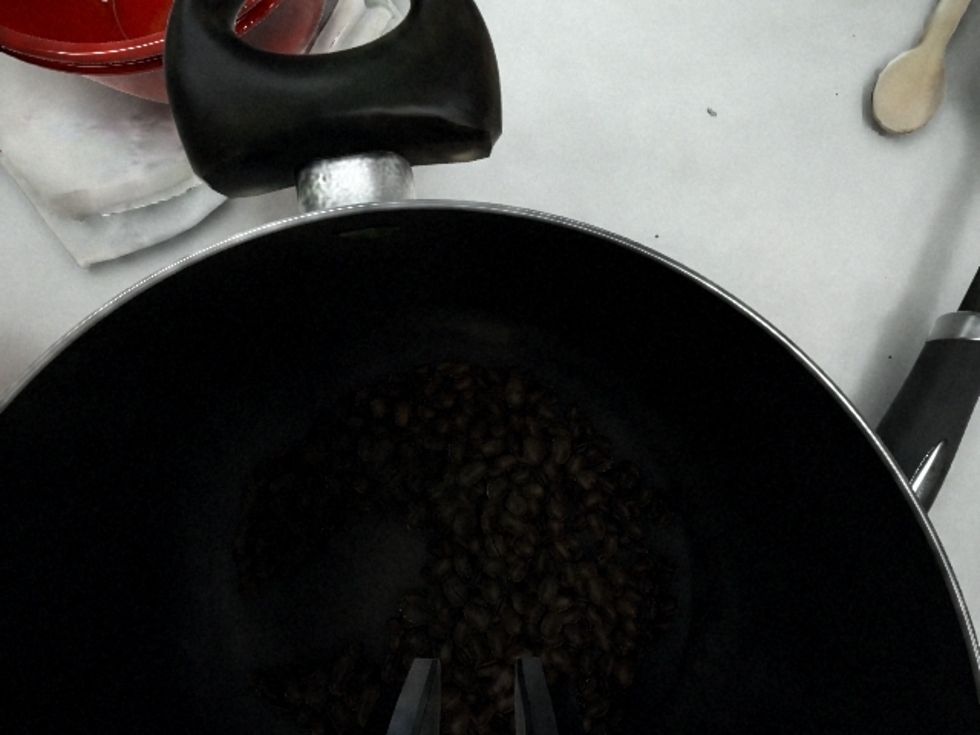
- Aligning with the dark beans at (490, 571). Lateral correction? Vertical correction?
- 0.4 cm right; 0.1 cm up
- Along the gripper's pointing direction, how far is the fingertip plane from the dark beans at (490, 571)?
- about 7.5 cm
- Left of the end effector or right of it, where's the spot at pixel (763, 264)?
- right
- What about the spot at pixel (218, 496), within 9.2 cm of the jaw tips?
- nope
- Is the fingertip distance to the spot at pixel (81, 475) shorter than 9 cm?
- nope
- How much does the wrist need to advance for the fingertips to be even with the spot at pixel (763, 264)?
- about 8.4 cm
